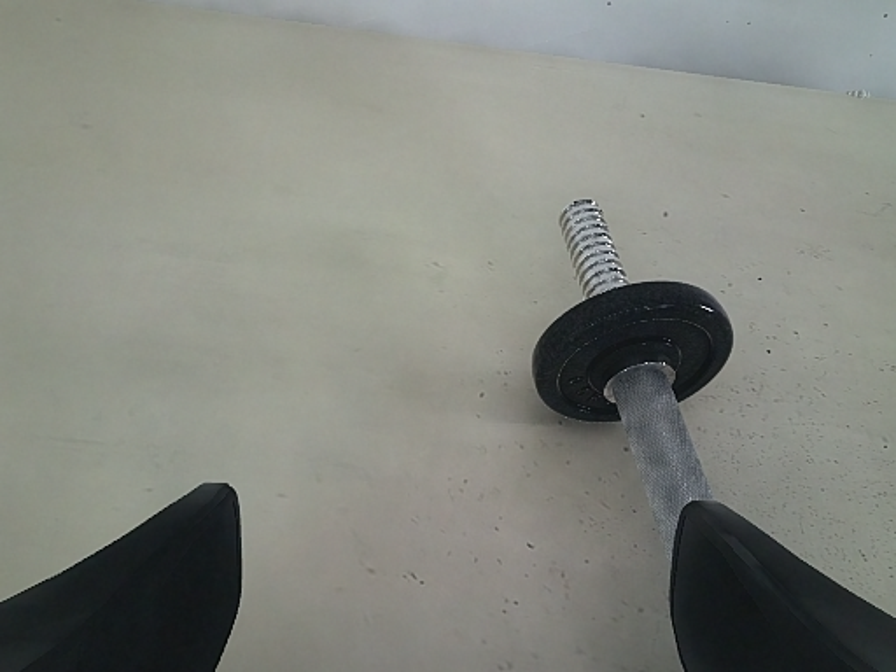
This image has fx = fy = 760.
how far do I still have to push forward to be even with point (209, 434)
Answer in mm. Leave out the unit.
224
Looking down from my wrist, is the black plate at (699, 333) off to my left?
No
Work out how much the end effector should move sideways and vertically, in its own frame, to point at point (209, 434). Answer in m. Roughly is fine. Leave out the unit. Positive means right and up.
[-0.12, -0.08]
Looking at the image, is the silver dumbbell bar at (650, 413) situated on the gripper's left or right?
right
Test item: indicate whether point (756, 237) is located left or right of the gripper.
right
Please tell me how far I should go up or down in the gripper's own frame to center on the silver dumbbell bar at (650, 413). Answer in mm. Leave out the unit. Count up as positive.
-59
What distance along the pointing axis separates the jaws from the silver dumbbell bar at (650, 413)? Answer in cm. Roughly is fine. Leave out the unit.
20
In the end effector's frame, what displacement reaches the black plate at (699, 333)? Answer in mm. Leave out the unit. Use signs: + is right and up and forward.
[108, -30, 225]
